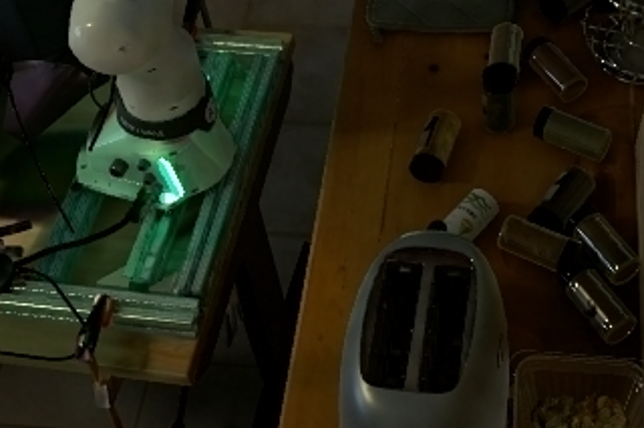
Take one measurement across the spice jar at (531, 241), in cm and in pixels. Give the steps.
Actual size ≈ 7.6 cm
Endpoints: (501, 229), (561, 254)
Size in pixels = √((561 − 501)² + (254 − 229)²) = 65 px
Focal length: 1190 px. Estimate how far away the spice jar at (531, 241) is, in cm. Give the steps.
Distance = focal length × actual size / size in pixels = 1190 × 7.6 / 65 = 139.1 cm
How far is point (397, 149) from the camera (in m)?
1.550
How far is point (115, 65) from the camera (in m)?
1.360
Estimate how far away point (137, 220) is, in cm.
160.3
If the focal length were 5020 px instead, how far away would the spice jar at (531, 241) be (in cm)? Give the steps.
Distance = focal length × actual size / size in pixels = 5020 × 7.6 / 65 = 587.0 cm
